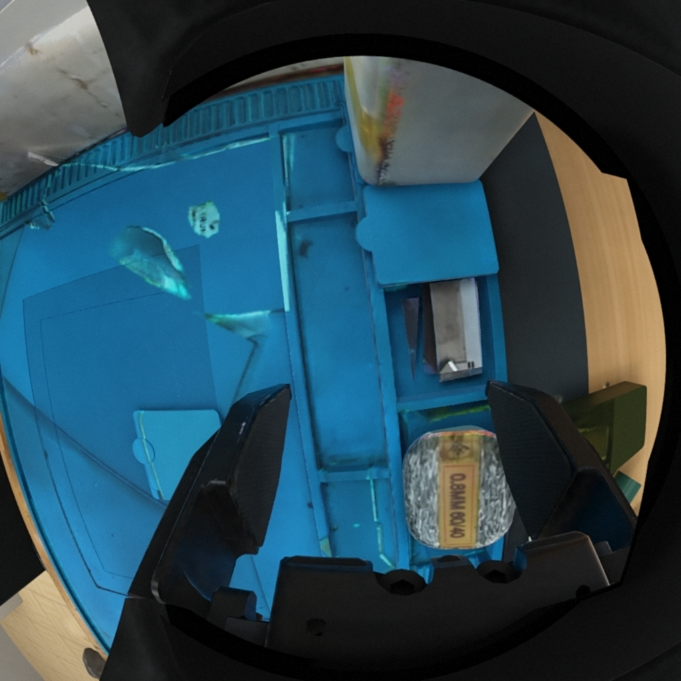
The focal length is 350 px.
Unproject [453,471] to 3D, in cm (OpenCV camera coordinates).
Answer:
(4.1, 4.8, 11.5)

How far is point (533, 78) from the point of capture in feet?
0.035

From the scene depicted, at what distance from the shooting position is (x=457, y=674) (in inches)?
0.37

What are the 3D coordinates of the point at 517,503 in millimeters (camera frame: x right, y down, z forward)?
(48, 44, 78)

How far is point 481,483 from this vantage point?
0.111 m

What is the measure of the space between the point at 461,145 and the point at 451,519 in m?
0.131

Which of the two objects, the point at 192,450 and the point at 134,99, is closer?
the point at 134,99

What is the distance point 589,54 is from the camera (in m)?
0.011

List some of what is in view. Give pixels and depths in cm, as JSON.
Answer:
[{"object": "silver metal blade", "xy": [458, 308], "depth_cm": 12.9}, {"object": "thin dark blade", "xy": [412, 318], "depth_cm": 13.2}]

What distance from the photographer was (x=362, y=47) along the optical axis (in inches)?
0.47

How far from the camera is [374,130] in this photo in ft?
0.270

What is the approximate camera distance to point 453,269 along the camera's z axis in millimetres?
121

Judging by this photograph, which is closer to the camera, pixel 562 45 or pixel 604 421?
pixel 562 45

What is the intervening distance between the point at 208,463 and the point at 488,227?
123 millimetres

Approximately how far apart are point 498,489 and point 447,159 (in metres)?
0.117

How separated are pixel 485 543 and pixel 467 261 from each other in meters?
0.112

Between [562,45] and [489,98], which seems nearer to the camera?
[562,45]

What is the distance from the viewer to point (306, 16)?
0.038ft
